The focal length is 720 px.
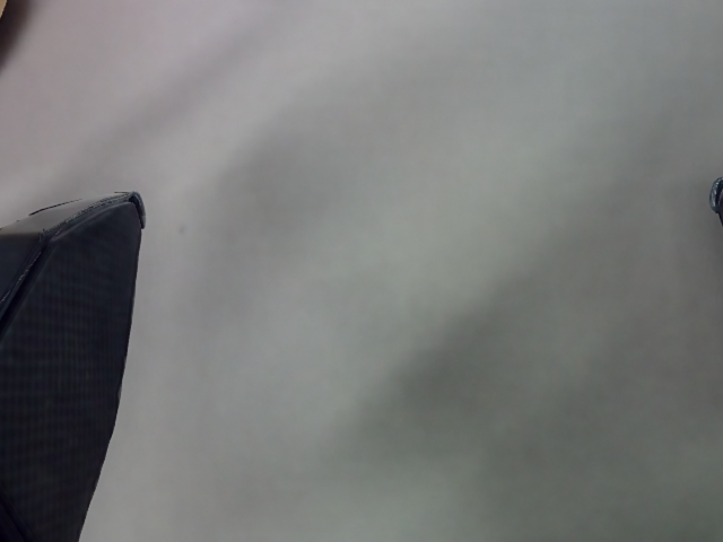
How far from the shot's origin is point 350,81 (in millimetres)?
133

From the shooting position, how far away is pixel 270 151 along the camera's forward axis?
0.132 metres

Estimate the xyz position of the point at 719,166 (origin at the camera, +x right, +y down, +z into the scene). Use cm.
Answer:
(6.5, -1.9, 12.9)

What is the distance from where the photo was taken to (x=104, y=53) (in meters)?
0.136

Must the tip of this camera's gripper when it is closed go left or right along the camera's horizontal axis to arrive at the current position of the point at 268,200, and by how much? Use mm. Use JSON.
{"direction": "left", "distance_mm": 27}

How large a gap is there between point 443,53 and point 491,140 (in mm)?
19

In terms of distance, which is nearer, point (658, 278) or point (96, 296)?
point (96, 296)

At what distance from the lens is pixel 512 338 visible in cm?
12.7

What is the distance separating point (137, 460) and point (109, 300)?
0.154 feet

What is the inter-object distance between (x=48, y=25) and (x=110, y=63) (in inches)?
0.56

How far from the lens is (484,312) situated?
127 millimetres

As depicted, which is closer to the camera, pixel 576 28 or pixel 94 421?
pixel 94 421

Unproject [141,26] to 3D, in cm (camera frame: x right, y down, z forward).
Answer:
(-4.1, -4.6, 13.6)

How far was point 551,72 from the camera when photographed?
132 millimetres

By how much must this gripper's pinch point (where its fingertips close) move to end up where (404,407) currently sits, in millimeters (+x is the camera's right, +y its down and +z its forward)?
(-3, 35, 19)

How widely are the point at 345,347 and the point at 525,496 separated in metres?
0.040

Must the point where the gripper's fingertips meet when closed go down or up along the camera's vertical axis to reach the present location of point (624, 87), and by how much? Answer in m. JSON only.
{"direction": "up", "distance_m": 0.022}

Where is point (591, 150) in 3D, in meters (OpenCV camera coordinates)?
(0.042, -0.022, 0.130)

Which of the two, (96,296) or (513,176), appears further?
(513,176)

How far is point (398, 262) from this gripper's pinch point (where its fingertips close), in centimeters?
2.5

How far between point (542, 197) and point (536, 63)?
0.083 feet

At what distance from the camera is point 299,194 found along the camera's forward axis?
131 mm

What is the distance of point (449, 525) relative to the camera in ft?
0.404

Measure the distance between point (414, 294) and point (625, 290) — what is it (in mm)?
38

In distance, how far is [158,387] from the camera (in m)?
0.128
